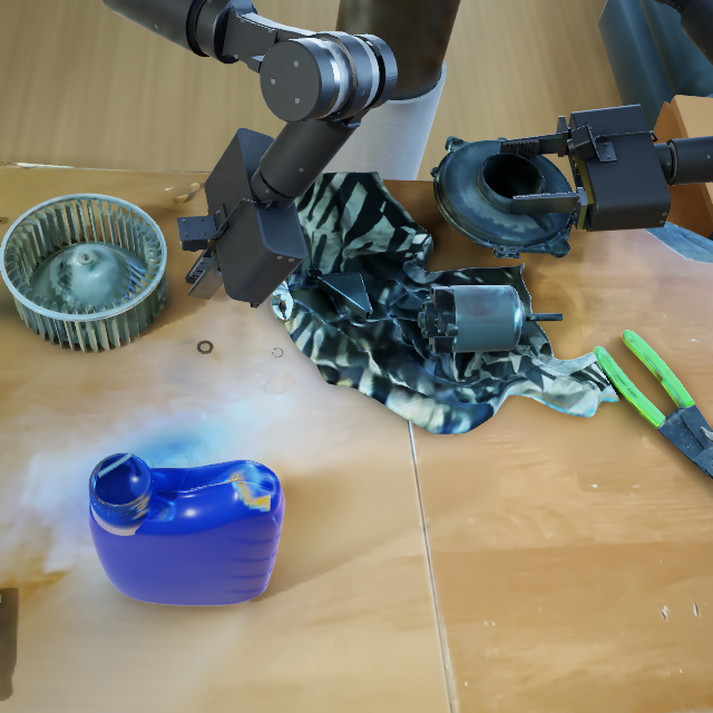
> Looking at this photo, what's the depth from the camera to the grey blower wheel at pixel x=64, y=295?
approx. 0.809 m
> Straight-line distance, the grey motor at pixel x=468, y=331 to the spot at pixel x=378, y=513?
approx. 0.193 m
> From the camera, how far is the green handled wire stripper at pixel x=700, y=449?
approx. 0.855 m
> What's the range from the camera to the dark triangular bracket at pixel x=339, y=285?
approx. 0.868 m
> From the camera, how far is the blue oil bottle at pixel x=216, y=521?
approx. 0.549 m
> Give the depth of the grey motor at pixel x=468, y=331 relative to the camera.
approx. 0.814 m
